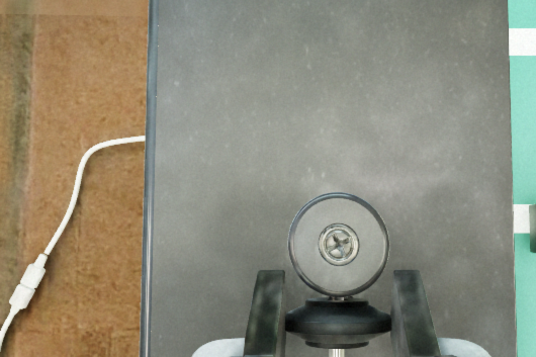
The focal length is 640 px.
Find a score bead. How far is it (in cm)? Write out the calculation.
Pixel: (355, 314)
Endpoints: (338, 300), (338, 348)
Size in the image = 348 − 300 = 48 px
Actual size ≈ 1.3 cm
Distance = focal length × actual size ÷ size in the image = 640 × 1.3 ÷ 48 = 17.3 cm
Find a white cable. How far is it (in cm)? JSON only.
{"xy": [32, 274], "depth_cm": 101.9}
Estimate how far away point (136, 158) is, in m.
1.059
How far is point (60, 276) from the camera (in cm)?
103.9
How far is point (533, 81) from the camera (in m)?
0.322
